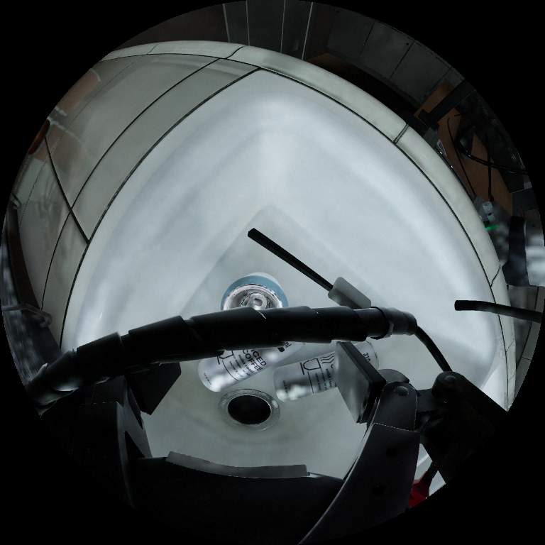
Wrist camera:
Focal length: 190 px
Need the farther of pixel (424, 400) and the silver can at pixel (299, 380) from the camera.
The silver can at pixel (299, 380) lies farther out.

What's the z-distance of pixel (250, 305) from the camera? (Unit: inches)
That's 6.3 in.

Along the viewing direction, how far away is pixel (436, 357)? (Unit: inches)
Somewhere near 2.1 in.

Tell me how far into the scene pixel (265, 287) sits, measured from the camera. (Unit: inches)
6.1 in, roughly.

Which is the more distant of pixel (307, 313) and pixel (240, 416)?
Pixel (240, 416) is more distant.

